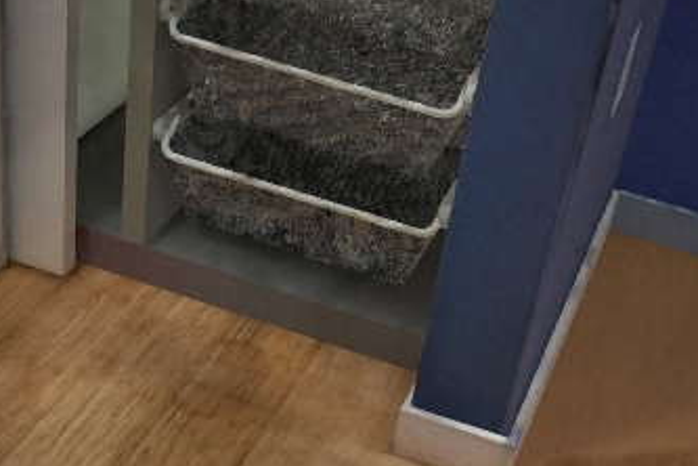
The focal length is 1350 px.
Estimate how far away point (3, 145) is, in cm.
197.0
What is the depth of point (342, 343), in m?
2.049
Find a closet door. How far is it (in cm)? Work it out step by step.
Location: (40, 162)
Endpoints: (2, 88), (77, 88)
Apparent size = 77 - 2 = 75 px
Physical size ≈ 11.1 cm
Depth = focal length * physical size / apparent size = 1350 * 11.1 / 75 = 199.8 cm
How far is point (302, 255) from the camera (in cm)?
205.6
